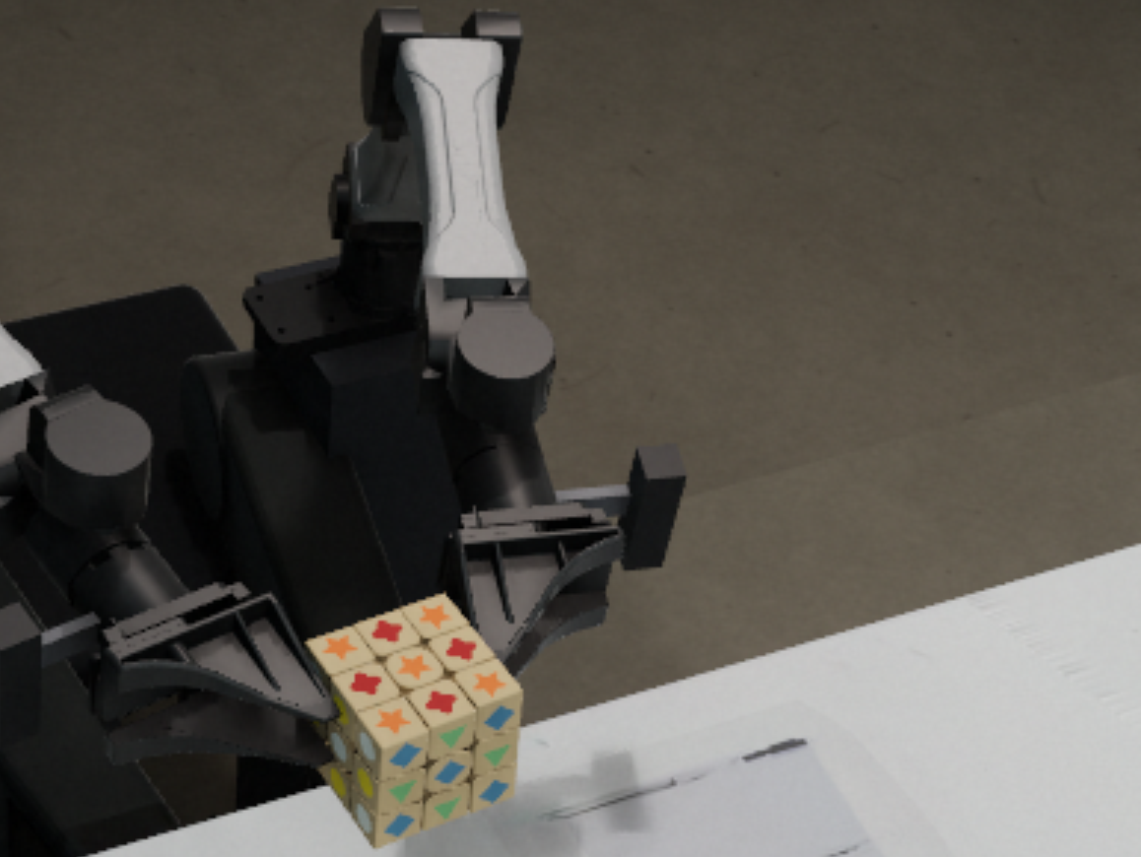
The real-world width of the bigger cube at (403, 666) is close to 0.1 m.
The distance from the camera to the bigger cube at (403, 666) is 1.8 m.
